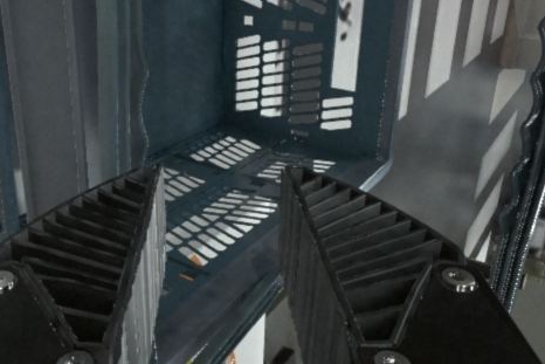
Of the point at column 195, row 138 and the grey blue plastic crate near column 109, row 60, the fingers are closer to the grey blue plastic crate near column 109, row 60.
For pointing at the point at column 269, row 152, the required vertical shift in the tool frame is down.
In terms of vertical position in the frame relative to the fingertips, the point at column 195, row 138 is further up.
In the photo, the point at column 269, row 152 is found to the right of the gripper.
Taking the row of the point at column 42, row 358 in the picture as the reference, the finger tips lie above it.
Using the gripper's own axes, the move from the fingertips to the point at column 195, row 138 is 13 mm to the left, 105 mm down and 325 mm forward.
